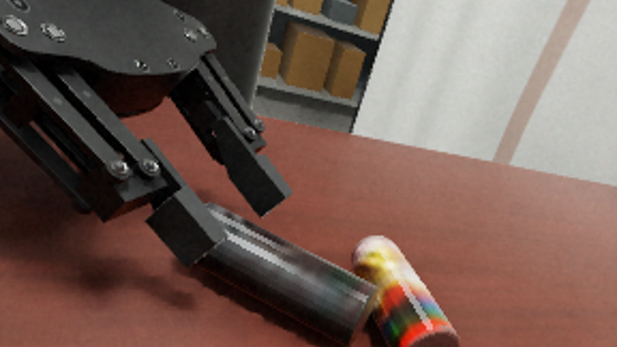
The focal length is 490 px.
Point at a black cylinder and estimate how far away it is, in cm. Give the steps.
Position in the image: (328, 313)
Edge pixels: (289, 280), (366, 318)
Apparent size = √((366 − 289)² + (318 − 280)²) = 86 px
Actual size ≈ 2.9 cm
Depth = focal length × actual size / apparent size = 490 × 2.9 / 86 = 16.5 cm
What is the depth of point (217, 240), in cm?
14.7
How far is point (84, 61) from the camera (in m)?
0.137
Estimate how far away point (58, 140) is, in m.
0.141
